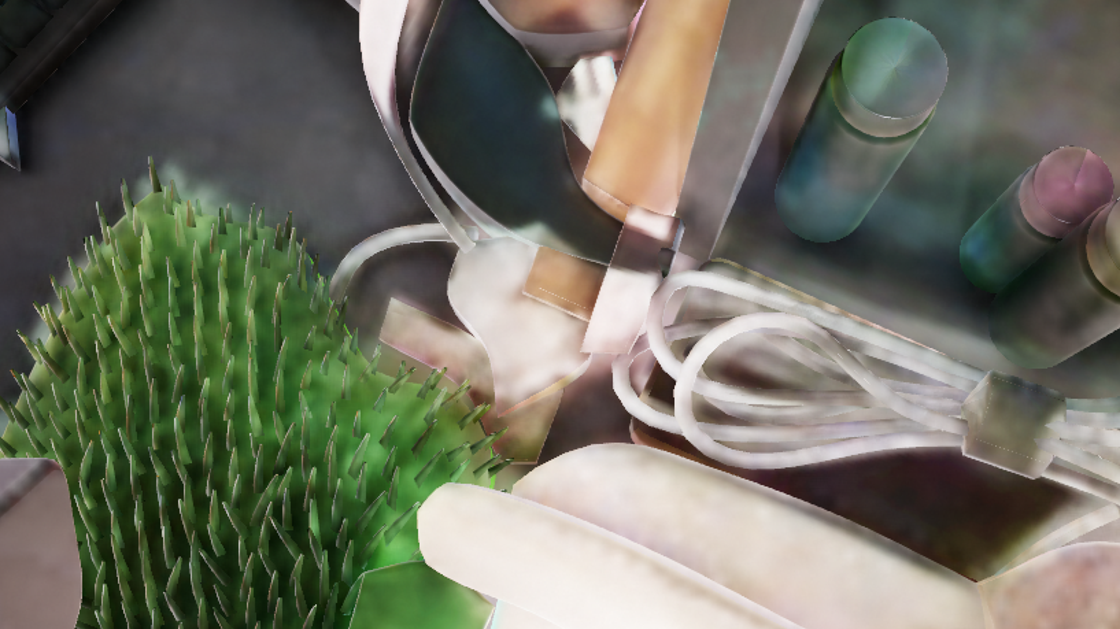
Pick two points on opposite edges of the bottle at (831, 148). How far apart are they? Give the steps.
Physical span ≈ 3.3 cm
Opposite edges: (799, 131), (889, 180)
Span in pixels = √((889 - 799)² + (180 - 131)²) = 102 px
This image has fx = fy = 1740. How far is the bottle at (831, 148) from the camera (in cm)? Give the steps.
Depth = focal length · physical span / span in pixels = 1740 · 3.3 / 102 = 56.3 cm
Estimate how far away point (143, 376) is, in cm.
56.0
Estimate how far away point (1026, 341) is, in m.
0.590
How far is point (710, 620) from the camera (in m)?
0.456
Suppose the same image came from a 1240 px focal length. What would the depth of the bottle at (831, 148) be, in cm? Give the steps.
Depth = focal length · physical span / span in pixels = 1240 · 3.3 / 102 = 40.1 cm
